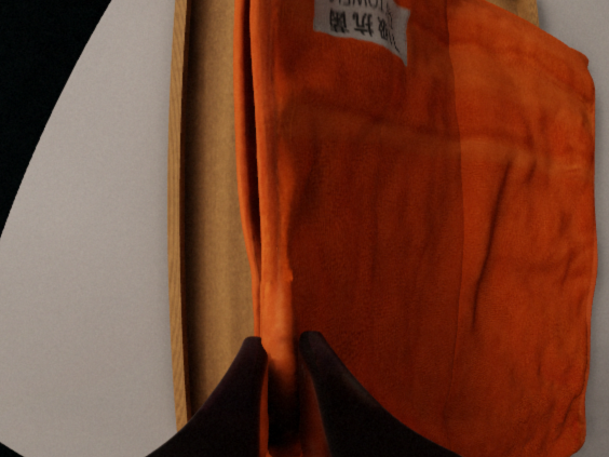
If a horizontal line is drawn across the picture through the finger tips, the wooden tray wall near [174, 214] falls above it.
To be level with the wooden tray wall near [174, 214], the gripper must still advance 18 centimeters.
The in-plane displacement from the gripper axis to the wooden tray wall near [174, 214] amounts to 6 centimeters to the left and 2 centimeters down.
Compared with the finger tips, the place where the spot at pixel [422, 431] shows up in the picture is lower.
